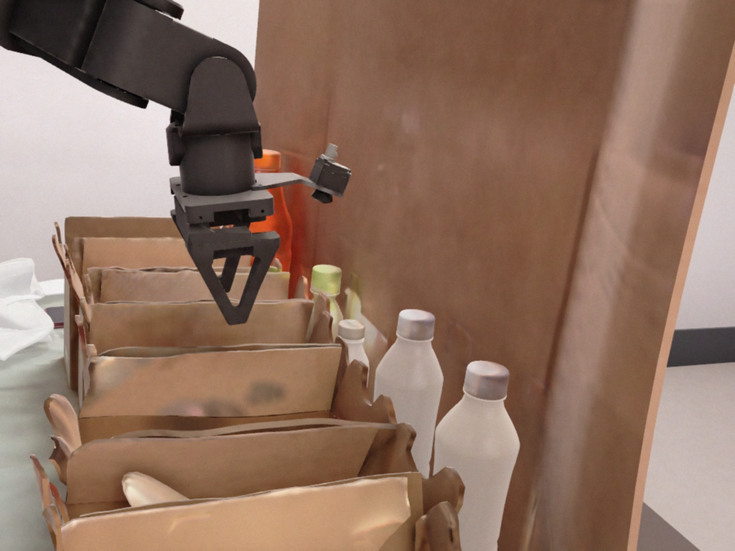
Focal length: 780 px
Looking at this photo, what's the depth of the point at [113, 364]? It's about 61 centimeters away.
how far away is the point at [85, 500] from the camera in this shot Roughly 51 centimeters from the viewpoint.
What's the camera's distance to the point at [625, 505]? It's roughly 36 centimeters from the lens.
